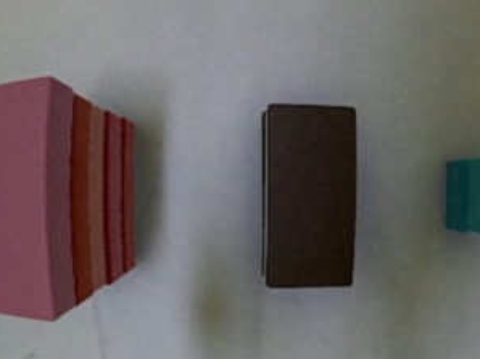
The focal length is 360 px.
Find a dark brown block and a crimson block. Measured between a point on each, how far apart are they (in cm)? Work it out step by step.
Dark brown block: pixel (305, 213), depth ≈ 11.2 cm
Crimson block: pixel (110, 205), depth ≈ 11.4 cm
Gap across the image ≈ 6.4 cm
Depth gap = 11.4 - 11.2 = 0.2 cm
Total distance = √(gap across the image² + depth gap²) = √(6.4² + 0.2²) = 6.4 cm
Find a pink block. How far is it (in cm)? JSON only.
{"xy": [33, 214], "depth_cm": 7.3}
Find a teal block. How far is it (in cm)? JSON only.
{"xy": [455, 208], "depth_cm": 13.1}
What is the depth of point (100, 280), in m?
0.108
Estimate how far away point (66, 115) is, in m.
0.080
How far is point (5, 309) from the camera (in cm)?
7.5
